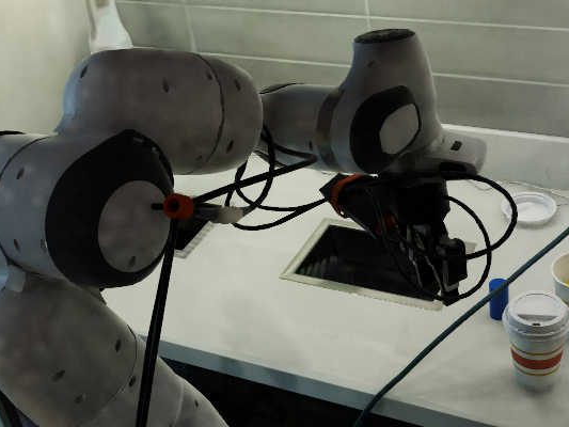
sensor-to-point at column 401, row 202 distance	44.1 inches.
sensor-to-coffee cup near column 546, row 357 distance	50.1 inches.
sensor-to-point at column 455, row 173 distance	41.4 inches.
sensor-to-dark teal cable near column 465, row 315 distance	52.8 inches.
